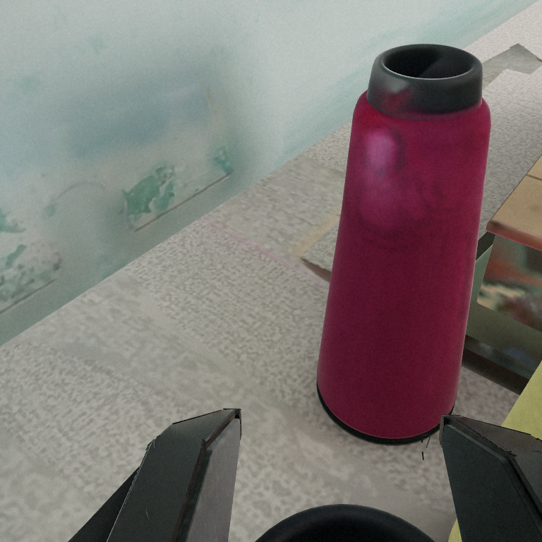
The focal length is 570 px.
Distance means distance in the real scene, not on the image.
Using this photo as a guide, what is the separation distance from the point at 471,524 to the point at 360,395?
0.573ft

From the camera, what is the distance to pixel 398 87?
0.180 meters

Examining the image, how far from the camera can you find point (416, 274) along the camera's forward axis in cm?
21.2

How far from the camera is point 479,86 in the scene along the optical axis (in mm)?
183

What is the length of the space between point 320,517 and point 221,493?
1.4 cm

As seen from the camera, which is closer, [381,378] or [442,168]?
[442,168]

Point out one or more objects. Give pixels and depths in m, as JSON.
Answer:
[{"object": "magenta thread cone", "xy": [394, 308], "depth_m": 0.223}]

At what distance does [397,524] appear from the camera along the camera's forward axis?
3.11 inches

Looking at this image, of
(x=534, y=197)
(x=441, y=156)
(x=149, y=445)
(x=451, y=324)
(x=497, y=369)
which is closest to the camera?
(x=149, y=445)

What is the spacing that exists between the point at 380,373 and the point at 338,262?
0.052 meters

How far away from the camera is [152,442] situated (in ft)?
0.247

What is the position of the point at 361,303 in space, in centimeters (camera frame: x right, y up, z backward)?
(3.6, -1.3, -22.9)

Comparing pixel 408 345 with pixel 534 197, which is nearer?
pixel 408 345

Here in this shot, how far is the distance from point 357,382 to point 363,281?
2.16 inches

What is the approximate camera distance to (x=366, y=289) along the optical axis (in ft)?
0.736

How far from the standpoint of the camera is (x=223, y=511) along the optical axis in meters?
0.085

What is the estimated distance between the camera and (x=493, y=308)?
0.275 meters

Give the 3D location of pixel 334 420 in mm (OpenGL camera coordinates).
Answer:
(31, -74, -282)
